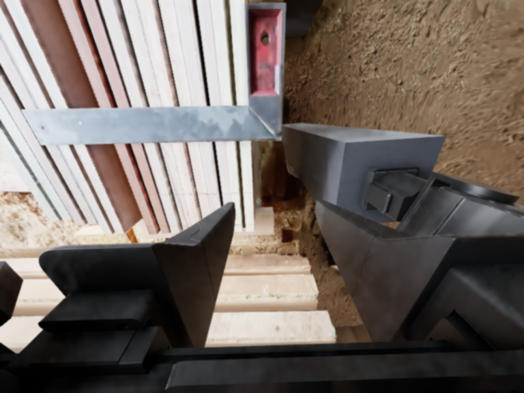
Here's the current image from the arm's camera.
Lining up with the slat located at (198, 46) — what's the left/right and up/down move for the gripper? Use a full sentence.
In the wrist camera view, aligning the jaws with the slat located at (198, 46) takes a move of 8.0 centimeters left and 13.0 centimeters up.

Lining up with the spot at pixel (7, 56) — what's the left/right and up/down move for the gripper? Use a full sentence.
In the wrist camera view, aligning the jaws with the spot at pixel (7, 56) takes a move of 28.4 centimeters left and 11.6 centimeters up.

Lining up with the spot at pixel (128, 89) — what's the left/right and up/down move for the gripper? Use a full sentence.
In the wrist camera view, aligning the jaws with the spot at pixel (128, 89) takes a move of 16.4 centimeters left and 8.6 centimeters up.

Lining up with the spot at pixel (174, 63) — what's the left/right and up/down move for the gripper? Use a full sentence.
In the wrist camera view, aligning the jaws with the spot at pixel (174, 63) takes a move of 10.6 centimeters left and 11.1 centimeters up.

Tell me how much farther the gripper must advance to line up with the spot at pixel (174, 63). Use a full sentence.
The remaining forward travel before the fingers are even with the spot at pixel (174, 63) is 13.5 centimeters.

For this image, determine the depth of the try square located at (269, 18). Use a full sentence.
The z-distance from the camera to the try square is 16.9 centimeters.

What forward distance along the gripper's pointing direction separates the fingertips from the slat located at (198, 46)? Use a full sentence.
The approach-axis offset between the TCP and the slat located at (198, 46) is 14.8 centimeters.

